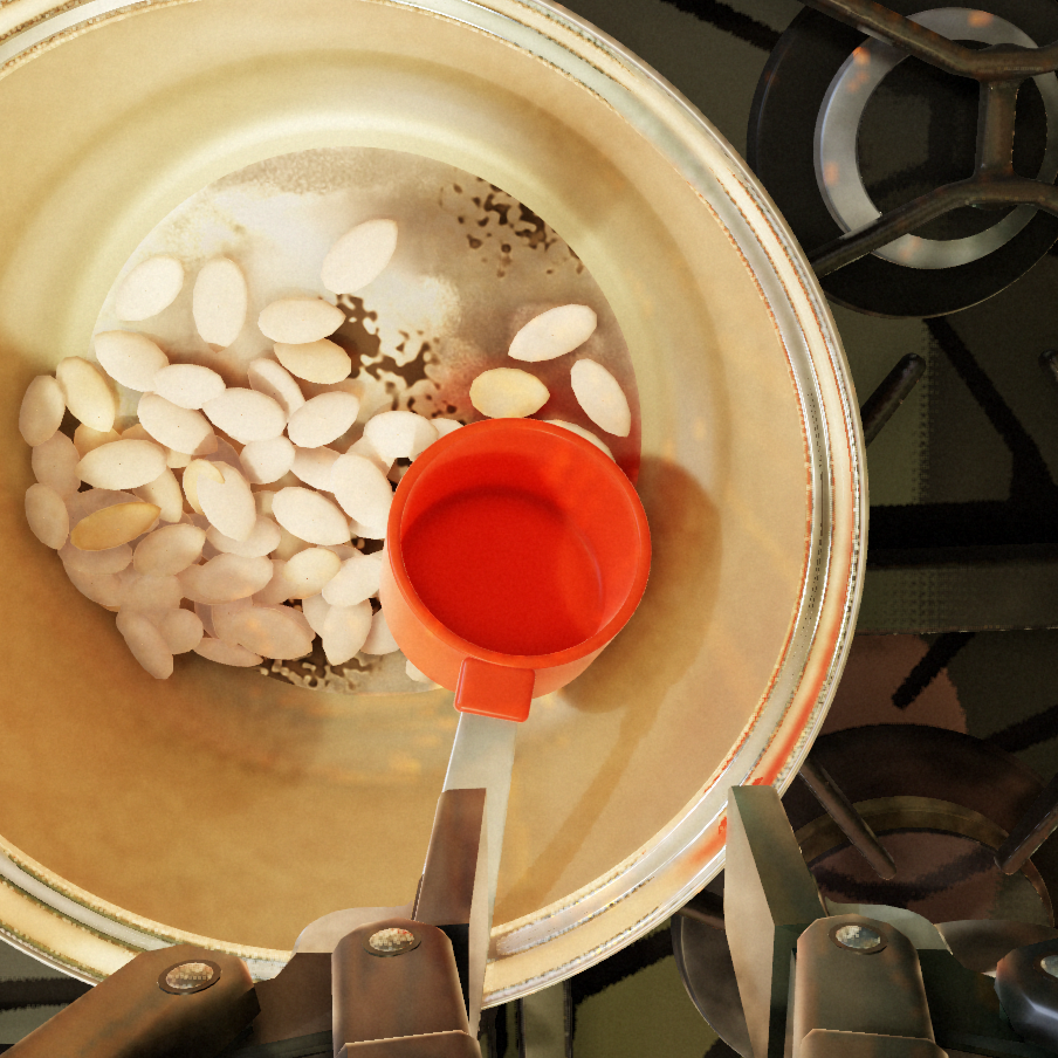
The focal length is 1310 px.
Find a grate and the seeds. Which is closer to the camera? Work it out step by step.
Grate: pixel (1010, 593), depth ≈ 33.8 cm
Seeds: pixel (266, 409), depth ≈ 27.6 cm
Comparison: 27.6 < 33.8
Answer: seeds
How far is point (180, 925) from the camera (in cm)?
24.6
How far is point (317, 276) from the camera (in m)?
0.276
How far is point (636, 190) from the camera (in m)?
0.257
